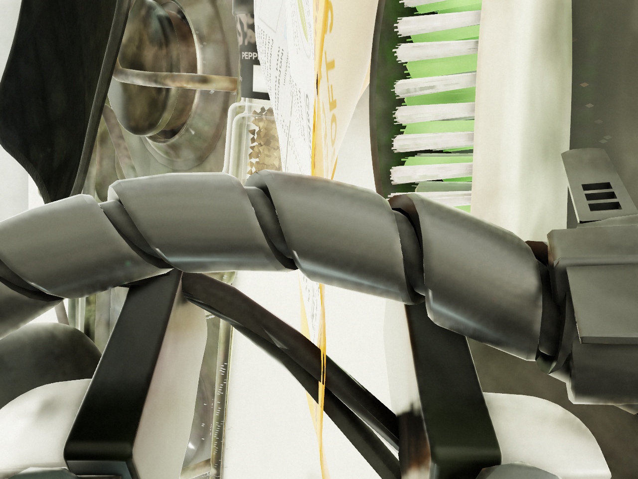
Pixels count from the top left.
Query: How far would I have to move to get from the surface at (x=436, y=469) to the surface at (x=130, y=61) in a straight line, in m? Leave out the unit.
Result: 0.376
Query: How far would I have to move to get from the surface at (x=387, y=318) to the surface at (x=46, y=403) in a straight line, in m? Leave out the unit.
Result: 0.051
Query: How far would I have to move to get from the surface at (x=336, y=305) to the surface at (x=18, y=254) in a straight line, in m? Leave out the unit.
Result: 0.224
